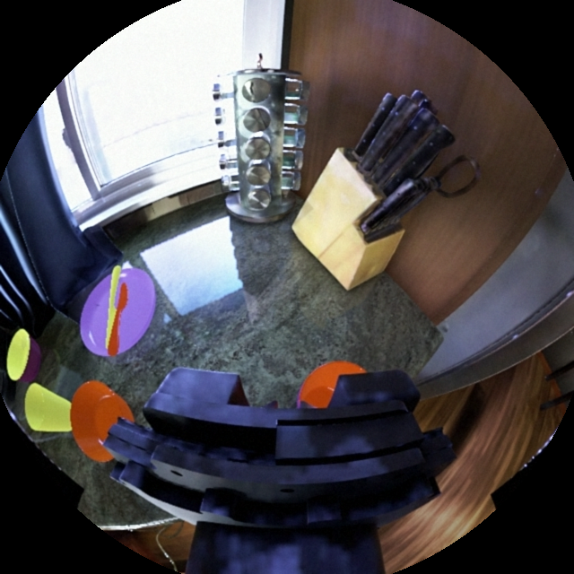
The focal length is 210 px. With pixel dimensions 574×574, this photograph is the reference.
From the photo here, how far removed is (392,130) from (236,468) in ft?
0.877

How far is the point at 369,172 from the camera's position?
8.81 inches

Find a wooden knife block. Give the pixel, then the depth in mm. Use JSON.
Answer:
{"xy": [363, 206], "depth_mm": 246}

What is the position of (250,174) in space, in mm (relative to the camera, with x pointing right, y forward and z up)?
(-69, 355, 213)

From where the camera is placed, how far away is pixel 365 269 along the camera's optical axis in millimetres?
336

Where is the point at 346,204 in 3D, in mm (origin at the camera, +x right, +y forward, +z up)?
(83, 270, 114)

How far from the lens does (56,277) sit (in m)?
0.242

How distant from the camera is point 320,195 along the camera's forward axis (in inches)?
12.04

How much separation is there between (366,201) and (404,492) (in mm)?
272

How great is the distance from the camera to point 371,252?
300 mm

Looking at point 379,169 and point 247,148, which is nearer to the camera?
point 379,169

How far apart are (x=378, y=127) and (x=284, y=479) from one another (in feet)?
0.941

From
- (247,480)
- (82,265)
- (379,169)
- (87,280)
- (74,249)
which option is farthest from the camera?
(87,280)

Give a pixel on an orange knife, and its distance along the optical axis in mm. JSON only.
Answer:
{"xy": [123, 296], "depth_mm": 318}

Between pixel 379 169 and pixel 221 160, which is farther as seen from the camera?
pixel 221 160

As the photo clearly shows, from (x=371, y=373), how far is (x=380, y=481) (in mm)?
28

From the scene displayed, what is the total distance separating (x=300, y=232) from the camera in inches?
16.34

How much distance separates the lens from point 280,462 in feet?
0.092

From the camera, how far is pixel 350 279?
34.3 centimetres
